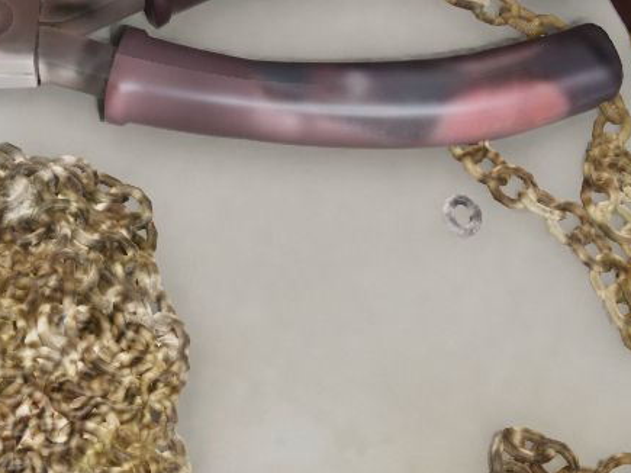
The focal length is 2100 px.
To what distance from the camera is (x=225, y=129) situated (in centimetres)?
35.8

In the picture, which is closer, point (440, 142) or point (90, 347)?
point (90, 347)

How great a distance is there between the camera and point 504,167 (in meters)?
0.36

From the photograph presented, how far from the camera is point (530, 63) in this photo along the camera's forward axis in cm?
36.0

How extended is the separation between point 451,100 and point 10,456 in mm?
96

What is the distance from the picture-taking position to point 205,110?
13.98 inches

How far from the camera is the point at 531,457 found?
1.096 ft

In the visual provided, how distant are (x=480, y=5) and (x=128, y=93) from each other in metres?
0.07

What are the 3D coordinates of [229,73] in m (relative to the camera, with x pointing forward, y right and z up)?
(0.356, -0.014, 0.028)

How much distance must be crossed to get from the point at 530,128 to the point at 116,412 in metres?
0.09

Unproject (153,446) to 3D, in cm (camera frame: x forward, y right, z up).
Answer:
(32.8, -2.5, -3.3)

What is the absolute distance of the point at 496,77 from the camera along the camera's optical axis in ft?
1.18

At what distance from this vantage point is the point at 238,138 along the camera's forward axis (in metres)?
0.36

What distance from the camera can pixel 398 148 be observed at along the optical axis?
36.2 cm

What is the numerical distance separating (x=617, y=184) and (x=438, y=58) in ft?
0.12
